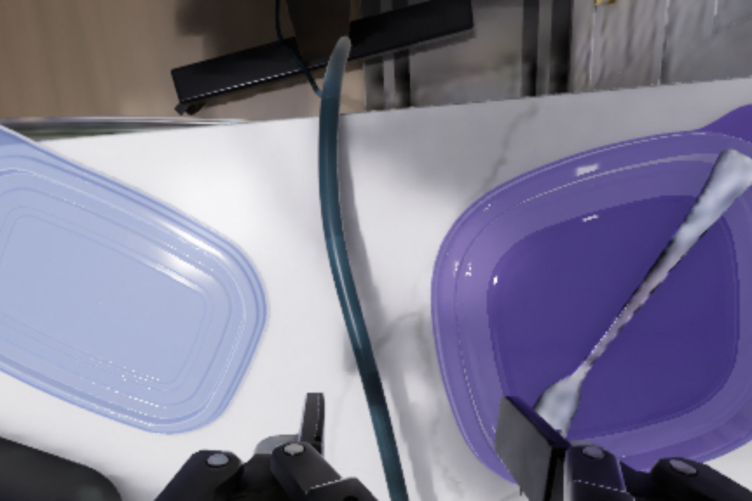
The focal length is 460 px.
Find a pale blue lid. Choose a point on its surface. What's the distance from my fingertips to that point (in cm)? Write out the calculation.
Where the fingertips would meet: pixel (407, 412), depth ~ 16.7 cm
Pale blue lid: pixel (11, 281), depth ~ 22.8 cm
Forward = object depth - fingertip depth = 22.8 - 16.7 = 6.1 cm
Right of the fingertips ~ -18.6 cm
Down from the fingertips ~ -5.2 cm
Distance = sqrt(forward**2 + right**2 + down**2) = sqrt(6.1**2 + (-18.6)**2 + (-5.2)**2) = 20.3 cm
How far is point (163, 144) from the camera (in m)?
0.21
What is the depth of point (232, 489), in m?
0.11
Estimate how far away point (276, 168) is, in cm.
21.4
